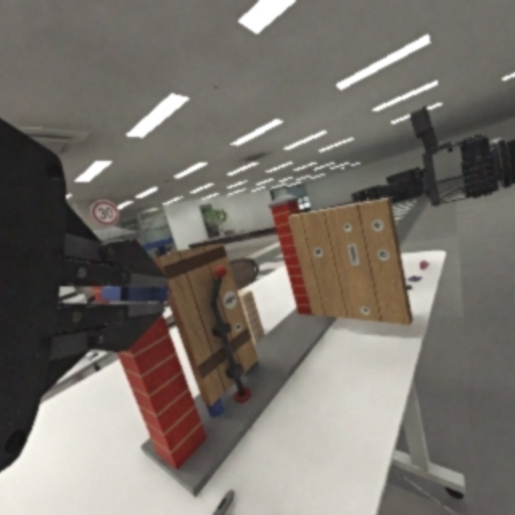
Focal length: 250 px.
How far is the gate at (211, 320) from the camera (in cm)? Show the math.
Actual span ≈ 18.9 cm
Endpoints: (187, 249), (233, 383)
Span in pixels = √((233 - 187)² + (383 - 249)²) = 142 px
Depth = focal length × actual span / span in pixels = 250 × 18.9 / 142 = 33.3 cm
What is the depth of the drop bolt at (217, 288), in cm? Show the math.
Actual span ≈ 7.8 cm
Endpoints: (216, 327), (218, 267)
Span in pixels = √((218 - 216)² + (327 - 267)²) = 60 px
Depth = focal length × actual span / span in pixels = 250 × 7.8 / 60 = 32.5 cm
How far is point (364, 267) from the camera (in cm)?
38.4
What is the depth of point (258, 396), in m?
0.331
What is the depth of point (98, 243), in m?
0.108
